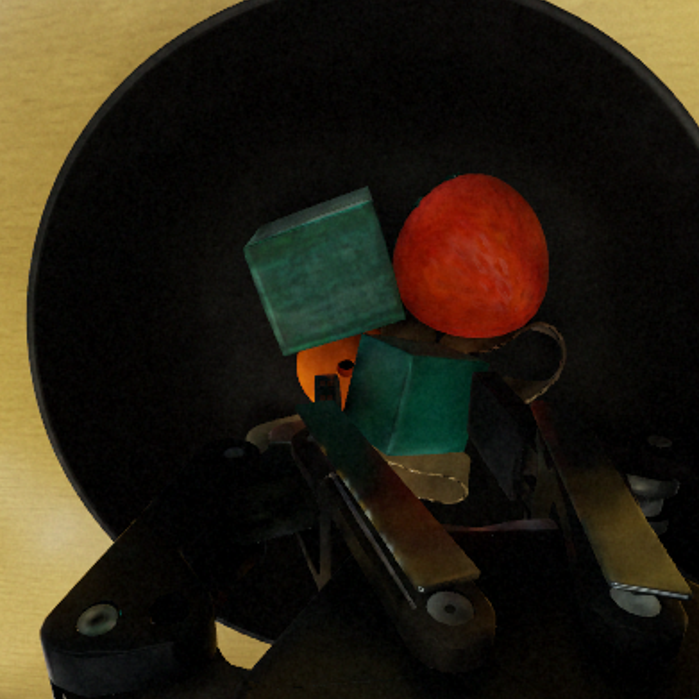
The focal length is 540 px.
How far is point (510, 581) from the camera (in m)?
0.084
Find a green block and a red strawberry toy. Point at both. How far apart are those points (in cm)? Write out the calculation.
Green block: at (319, 272), depth ≈ 15.4 cm
Red strawberry toy: at (490, 281), depth ≈ 13.5 cm
Difference across the image ≈ 4.3 cm
Depth difference = 15.4 − 13.5 = 1.9 cm
Distance = √(difference across the image² + depth difference²) = √(4.3² + 1.9²) = 4.7 cm
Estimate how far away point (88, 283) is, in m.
0.154
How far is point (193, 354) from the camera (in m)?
0.191
